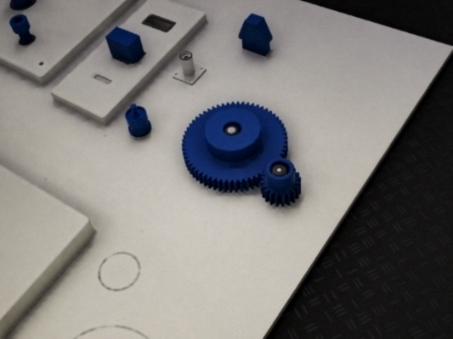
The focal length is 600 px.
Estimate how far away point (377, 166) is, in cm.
34.5
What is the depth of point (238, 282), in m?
0.309
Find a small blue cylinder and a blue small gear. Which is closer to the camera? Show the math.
Small blue cylinder: at (140, 126), depth ≈ 37.3 cm
Blue small gear: at (277, 191), depth ≈ 32.6 cm
Depths: 32.6 < 37.3
Answer: blue small gear
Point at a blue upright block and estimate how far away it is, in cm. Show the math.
Pixel: (257, 39)
Edge pixels: (241, 28), (271, 39)
Apparent size = √((271 - 241)² + (39 - 28)²) = 32 px
Real size ≈ 2.2 cm
Distance from the camera = focal length × real size / apparent size = 600 × 2.2 / 32 = 41.2 cm
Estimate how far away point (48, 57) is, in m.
0.429
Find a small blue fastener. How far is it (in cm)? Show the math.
Pixel: (19, 25)
Edge pixels: (15, 15), (28, 42)
Apparent size = √((28 - 15)² + (42 - 15)²) = 30 px
Real size ≈ 2.1 cm
Distance from the camera = focal length × real size / apparent size = 600 × 2.1 / 30 = 42.0 cm
